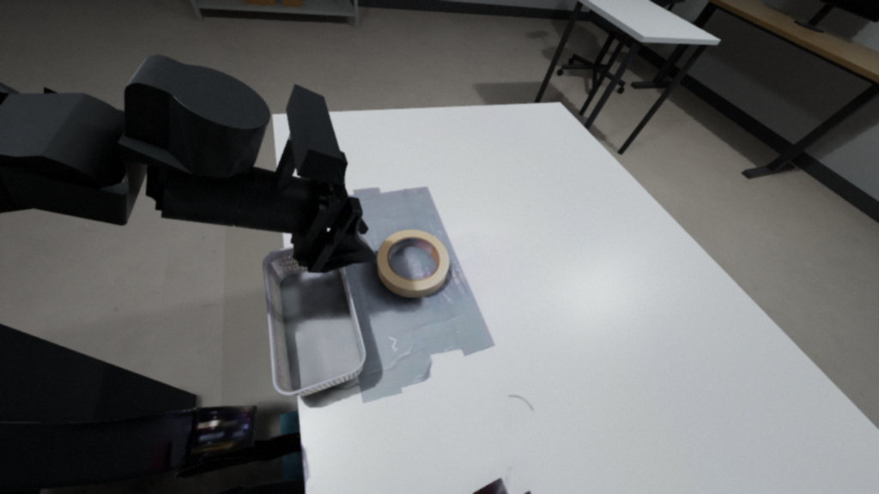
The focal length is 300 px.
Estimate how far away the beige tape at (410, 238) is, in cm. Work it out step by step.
Physical span ~ 10.7 cm
Opposite edges: (377, 263), (448, 263)
Span in pixels = 448 - 377 = 71 px
Depth = focal length * physical span / span in pixels = 300 * 10.7 / 71 = 45.2 cm
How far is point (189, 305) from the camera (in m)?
1.110
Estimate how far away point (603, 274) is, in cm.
53.1
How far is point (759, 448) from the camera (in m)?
0.399
